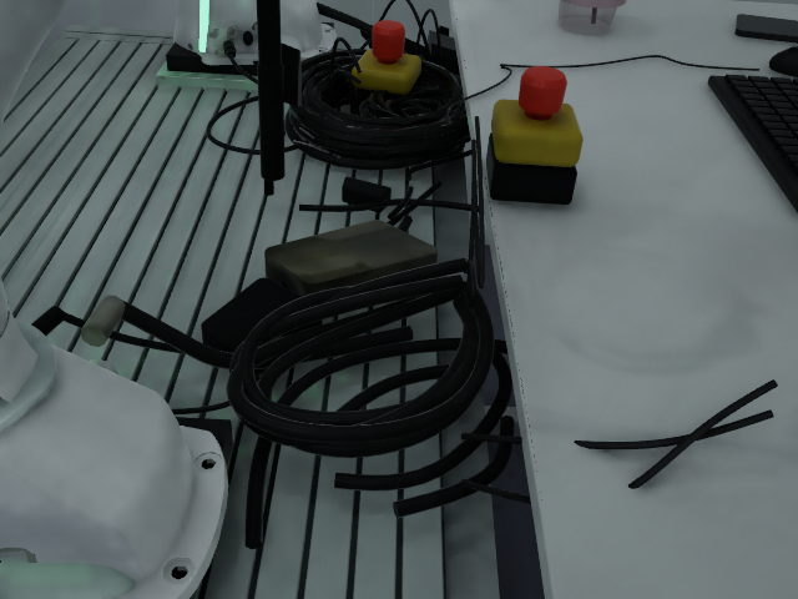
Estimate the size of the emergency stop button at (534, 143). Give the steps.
Real size ~ 11.6 cm
Edges: (531, 202), (540, 66)
Apparent size = sqrt((540 - 531)**2 + (202 - 66)**2) = 136 px
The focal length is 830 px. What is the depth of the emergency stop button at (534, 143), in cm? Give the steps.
Distance from the camera = focal length * real size / apparent size = 830 * 11.6 / 136 = 70.8 cm
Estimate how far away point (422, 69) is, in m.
1.05
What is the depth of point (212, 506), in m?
0.50
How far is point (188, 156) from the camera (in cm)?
93.7
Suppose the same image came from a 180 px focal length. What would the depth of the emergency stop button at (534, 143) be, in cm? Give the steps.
Distance from the camera = focal length * real size / apparent size = 180 * 11.6 / 136 = 15.4 cm
